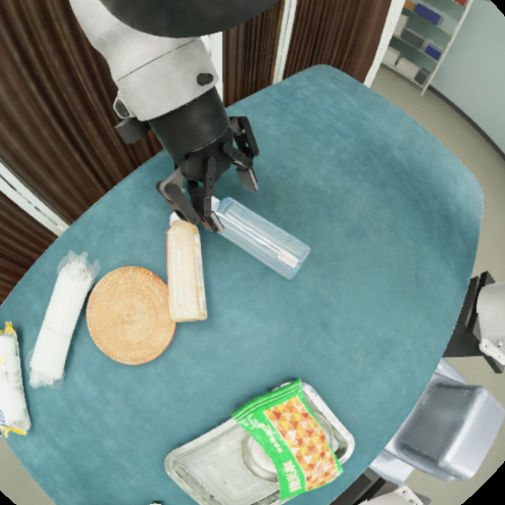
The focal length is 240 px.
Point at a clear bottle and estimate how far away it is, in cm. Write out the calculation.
Pixel: (253, 233)
Edges: (246, 251), (266, 220)
Span in pixels = √((266 − 246)² + (251 − 220)²) = 37 px
Actual span ≈ 5.3 cm
Distance from the camera = focal length × actual span ÷ span in pixels = 240 × 5.3 ÷ 37 = 34.4 cm
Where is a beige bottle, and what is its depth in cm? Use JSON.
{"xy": [190, 294], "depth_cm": 29.8}
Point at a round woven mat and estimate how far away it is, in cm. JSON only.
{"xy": [118, 302], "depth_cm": 32.8}
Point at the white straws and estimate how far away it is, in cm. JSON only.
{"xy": [49, 359], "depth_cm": 25.0}
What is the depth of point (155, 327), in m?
0.316
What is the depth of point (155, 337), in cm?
31.1
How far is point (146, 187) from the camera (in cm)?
41.7
